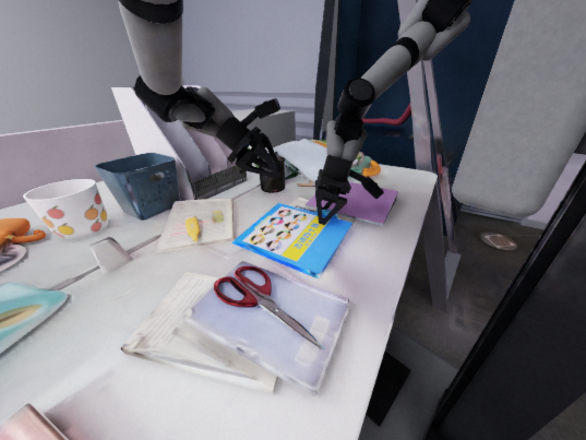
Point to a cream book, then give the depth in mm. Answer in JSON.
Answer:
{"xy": [187, 345], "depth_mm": 309}

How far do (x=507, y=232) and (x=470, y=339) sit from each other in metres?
1.170

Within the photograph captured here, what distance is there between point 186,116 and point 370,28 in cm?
157.0

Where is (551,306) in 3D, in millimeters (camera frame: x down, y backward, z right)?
(113, -295, 340)

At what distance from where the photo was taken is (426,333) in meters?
1.056

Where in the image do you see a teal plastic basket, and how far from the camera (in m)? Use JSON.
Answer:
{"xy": [144, 188], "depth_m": 0.582}

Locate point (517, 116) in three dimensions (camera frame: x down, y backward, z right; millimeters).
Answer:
(-106, -232, 232)

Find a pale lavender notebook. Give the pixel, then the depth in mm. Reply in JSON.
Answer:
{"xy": [295, 355], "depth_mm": 281}

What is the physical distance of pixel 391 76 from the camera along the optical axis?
475mm

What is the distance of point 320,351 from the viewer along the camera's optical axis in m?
0.285

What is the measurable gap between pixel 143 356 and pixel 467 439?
0.647m

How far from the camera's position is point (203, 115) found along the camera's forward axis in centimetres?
43.4

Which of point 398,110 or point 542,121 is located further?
point 398,110

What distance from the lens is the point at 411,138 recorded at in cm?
155.1

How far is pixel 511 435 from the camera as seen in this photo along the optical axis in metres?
0.403

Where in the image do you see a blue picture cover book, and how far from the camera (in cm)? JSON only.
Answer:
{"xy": [274, 229], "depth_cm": 53.5}

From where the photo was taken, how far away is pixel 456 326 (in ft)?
3.531

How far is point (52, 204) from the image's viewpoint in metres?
0.495

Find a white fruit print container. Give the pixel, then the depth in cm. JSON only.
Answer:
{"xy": [80, 218], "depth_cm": 53.1}

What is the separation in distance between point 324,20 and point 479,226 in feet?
5.870

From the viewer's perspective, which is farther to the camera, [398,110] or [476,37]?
[398,110]

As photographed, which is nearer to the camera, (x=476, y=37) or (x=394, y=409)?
(x=394, y=409)
